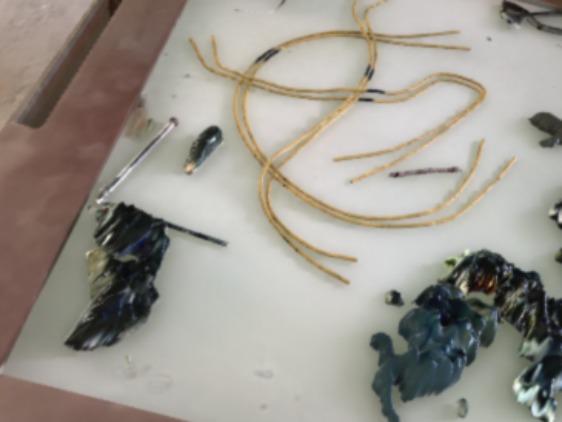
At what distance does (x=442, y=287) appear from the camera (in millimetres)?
408

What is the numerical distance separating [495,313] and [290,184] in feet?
0.61

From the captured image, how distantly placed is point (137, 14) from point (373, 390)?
0.41 meters

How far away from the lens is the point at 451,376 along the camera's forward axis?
0.37 meters

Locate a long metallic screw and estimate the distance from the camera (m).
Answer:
(148, 148), 0.444 m

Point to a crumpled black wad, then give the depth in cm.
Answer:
(525, 301), 41.4 cm

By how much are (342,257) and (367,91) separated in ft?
0.63

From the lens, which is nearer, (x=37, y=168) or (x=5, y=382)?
(x=5, y=382)

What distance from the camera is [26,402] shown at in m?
0.32

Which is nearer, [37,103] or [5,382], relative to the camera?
[5,382]

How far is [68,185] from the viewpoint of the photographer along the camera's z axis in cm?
40.8

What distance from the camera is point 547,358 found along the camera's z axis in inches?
15.48

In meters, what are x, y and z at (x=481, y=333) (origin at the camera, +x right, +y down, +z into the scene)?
(0.145, 0.089, 0.396)

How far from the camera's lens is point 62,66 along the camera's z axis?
50.2cm

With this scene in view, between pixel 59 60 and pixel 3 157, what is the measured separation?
12.7 cm

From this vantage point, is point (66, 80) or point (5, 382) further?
point (66, 80)

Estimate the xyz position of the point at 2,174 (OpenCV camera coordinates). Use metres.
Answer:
(-0.212, -0.028, 0.402)

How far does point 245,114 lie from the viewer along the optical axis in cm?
48.9

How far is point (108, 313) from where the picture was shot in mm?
346
